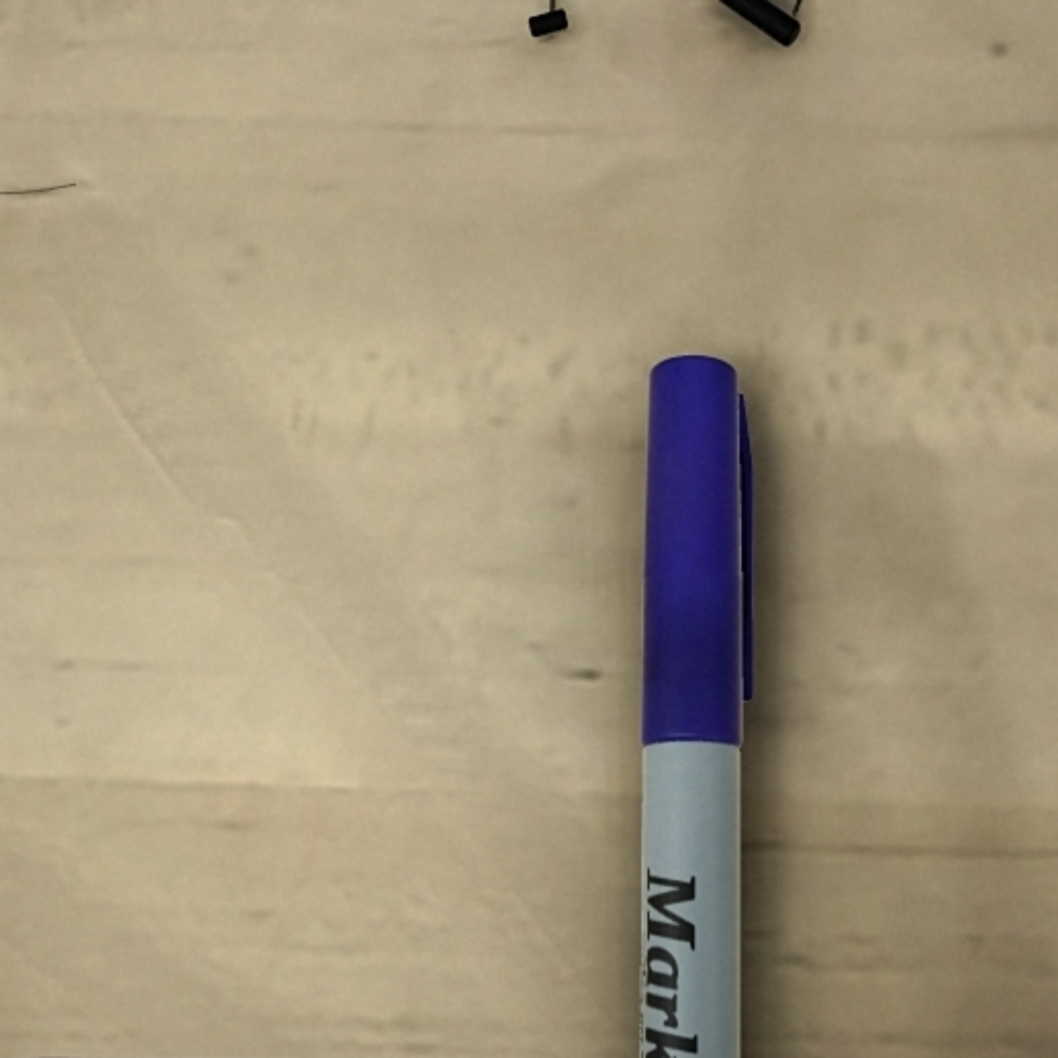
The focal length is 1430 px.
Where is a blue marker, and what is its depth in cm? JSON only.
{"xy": [672, 1018], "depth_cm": 15.4}
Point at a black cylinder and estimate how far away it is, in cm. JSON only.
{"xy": [766, 21], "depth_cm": 19.6}
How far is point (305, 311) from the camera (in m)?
0.190
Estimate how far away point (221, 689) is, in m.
0.178
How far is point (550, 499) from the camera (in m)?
0.183
